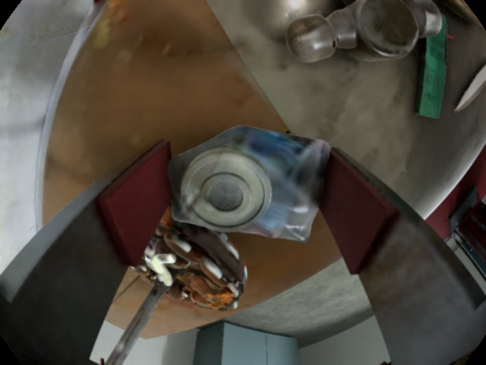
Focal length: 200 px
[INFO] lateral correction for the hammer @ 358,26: right
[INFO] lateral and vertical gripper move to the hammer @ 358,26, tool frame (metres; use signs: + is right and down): [0.062, -0.075]
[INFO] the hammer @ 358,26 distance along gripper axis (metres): 0.036
